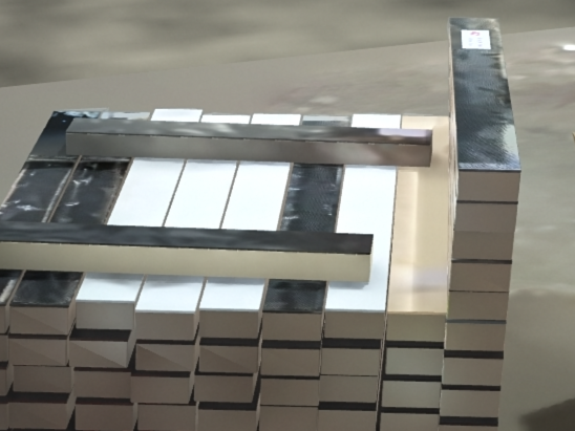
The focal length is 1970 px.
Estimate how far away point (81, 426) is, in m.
1.462
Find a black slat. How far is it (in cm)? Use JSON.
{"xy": [45, 310], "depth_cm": 143.7}
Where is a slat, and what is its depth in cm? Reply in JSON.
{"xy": [186, 136], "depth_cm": 172.4}
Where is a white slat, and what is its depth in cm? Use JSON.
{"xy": [165, 314], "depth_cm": 142.8}
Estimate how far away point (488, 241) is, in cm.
138.8
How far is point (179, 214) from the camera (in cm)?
160.6
